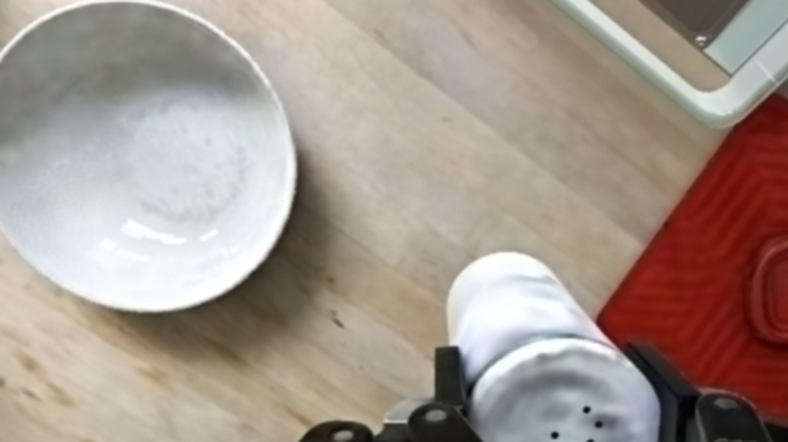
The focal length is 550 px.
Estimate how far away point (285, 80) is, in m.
0.30
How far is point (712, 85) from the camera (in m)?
0.32
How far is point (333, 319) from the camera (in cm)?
33.3
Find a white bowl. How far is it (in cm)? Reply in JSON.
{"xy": [165, 190], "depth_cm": 30.3}
